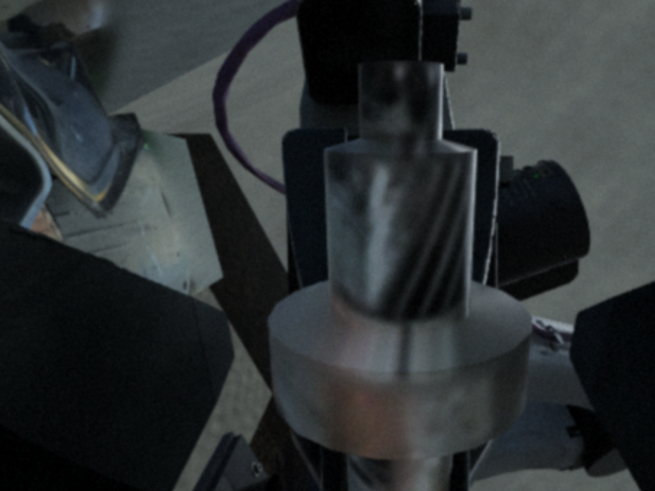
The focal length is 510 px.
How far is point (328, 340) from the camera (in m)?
0.081
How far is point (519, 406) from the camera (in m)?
0.086
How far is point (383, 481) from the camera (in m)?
0.093
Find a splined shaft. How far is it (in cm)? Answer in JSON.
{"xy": [352, 367], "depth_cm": 7.3}
